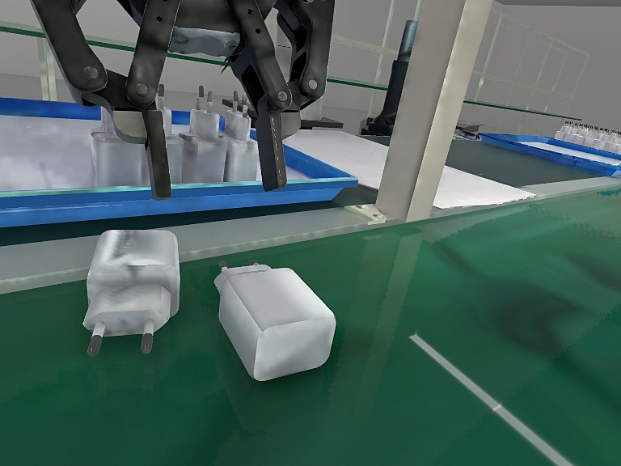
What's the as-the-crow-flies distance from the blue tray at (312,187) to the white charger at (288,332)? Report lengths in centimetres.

20.6 cm

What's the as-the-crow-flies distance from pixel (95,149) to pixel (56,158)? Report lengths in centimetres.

10.3 cm

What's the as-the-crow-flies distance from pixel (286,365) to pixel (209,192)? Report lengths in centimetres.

16.5 cm

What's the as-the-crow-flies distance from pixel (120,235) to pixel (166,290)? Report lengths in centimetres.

4.4 cm

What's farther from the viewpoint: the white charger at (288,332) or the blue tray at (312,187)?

the blue tray

